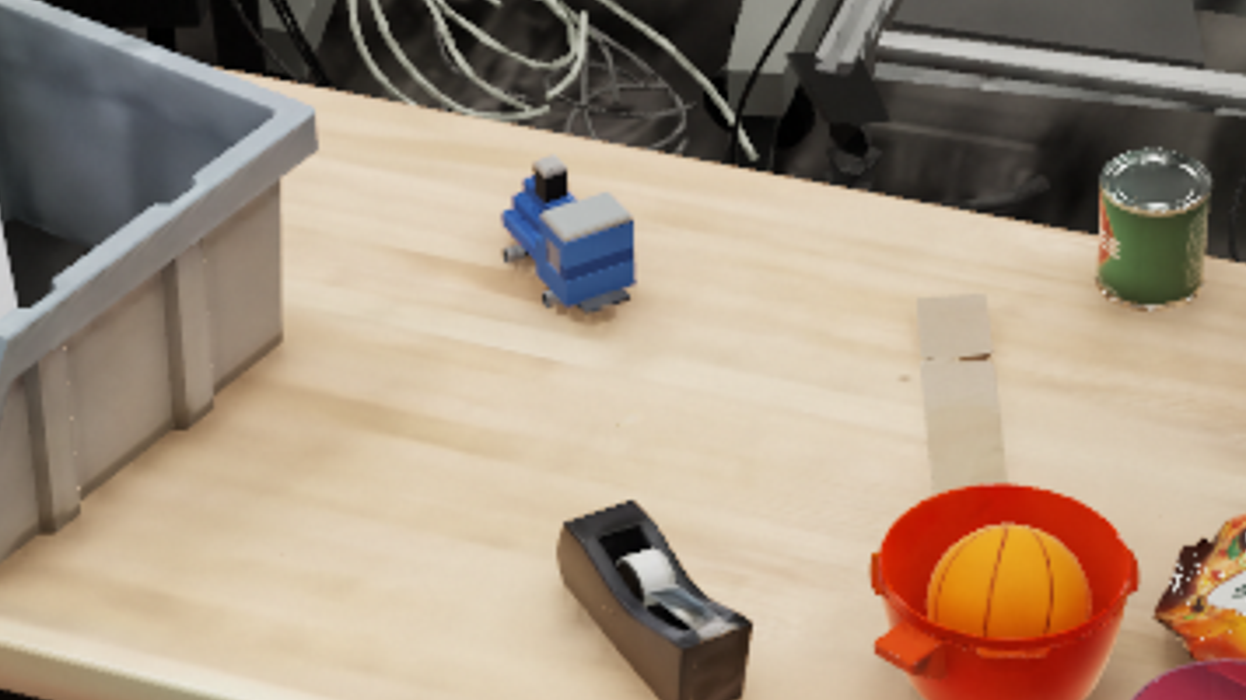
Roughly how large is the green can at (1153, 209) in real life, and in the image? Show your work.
Actual size ≈ 10.0 cm
Edges: (1149, 311), (1156, 150)
Size in the image = √((1156 − 1149)² + (311 − 150)²) = 161 px
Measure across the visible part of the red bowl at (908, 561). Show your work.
Actual size ≈ 14.0 cm
Edges: (878, 552), (1112, 648)
Size in the image = √((1112 − 878)² + (648 − 552)²) = 253 px
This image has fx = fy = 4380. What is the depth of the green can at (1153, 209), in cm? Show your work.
Depth = focal length × actual size ÷ size in the image = 4380 × 10.0 ÷ 161 = 272.0 cm
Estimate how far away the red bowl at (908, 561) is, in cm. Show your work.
Depth = focal length × actual size ÷ size in the image = 4380 × 14.0 ÷ 253 = 242.4 cm
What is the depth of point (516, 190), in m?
2.847
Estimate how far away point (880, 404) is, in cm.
264.5
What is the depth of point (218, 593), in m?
2.546
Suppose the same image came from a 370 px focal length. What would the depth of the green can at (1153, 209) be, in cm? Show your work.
Depth = focal length × actual size ÷ size in the image = 370 × 10.0 ÷ 161 = 23.0 cm
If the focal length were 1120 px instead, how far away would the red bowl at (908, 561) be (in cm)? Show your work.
Depth = focal length × actual size ÷ size in the image = 1120 × 14.0 ÷ 253 = 62.0 cm
